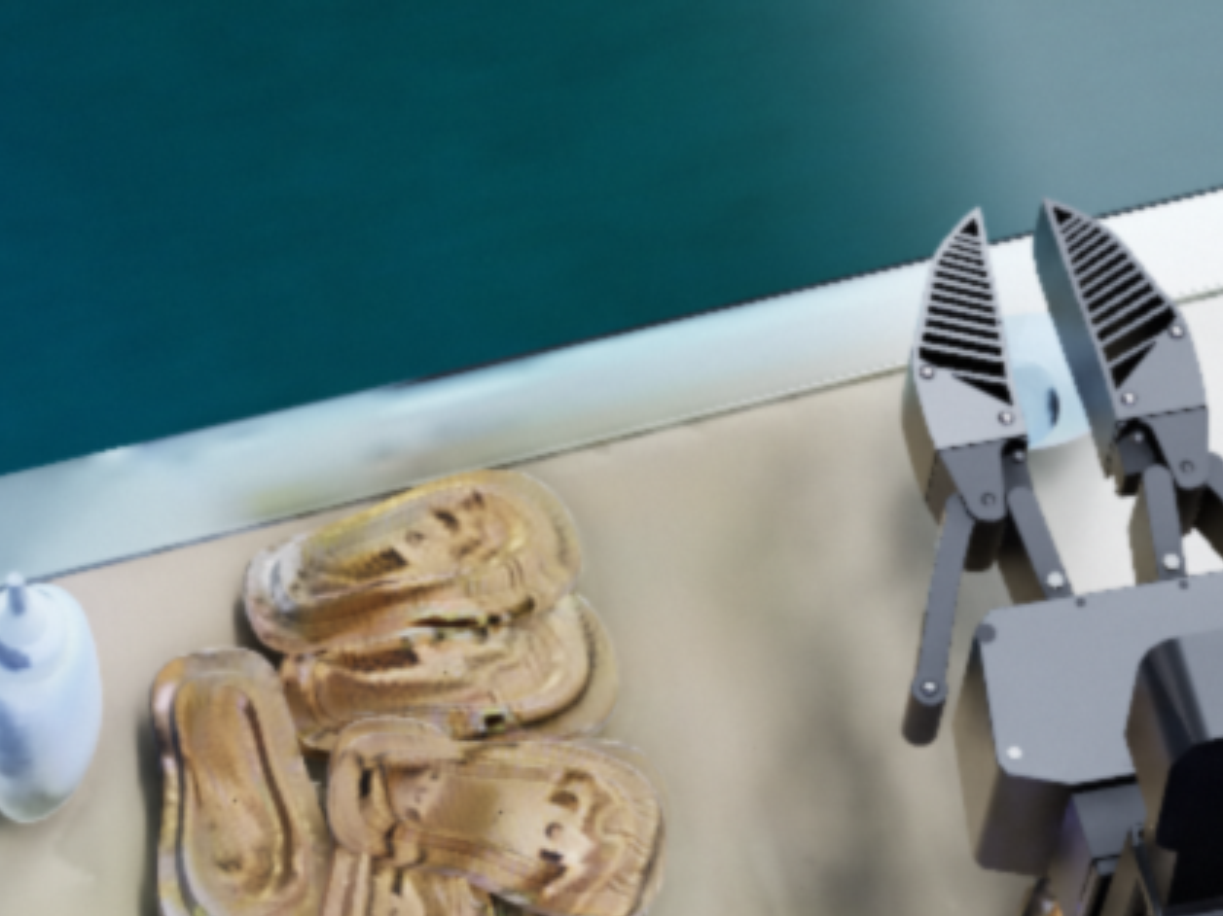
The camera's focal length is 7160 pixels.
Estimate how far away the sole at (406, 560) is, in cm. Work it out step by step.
Real size ~ 8.4 cm
Opposite edges: (242, 588), (577, 532)
Size in pixels = sqrt((577 - 242)**2 + (588 - 532)**2) = 340 px
Distance from the camera = focal length * real size / size in pixels = 7160 * 8.4 / 340 = 176.9 cm
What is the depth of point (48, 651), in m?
1.697
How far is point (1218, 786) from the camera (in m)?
1.533
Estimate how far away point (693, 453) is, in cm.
179.9
